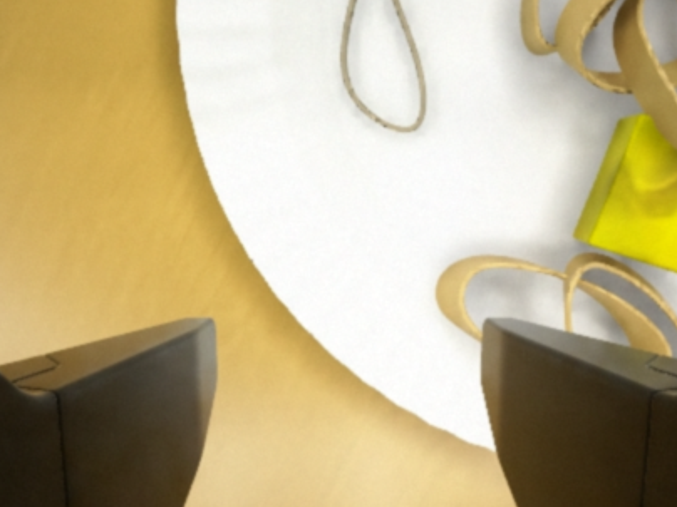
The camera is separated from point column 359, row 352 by 189 mm.
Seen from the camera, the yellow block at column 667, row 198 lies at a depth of 175 mm.
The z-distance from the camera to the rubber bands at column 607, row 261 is 185 mm.
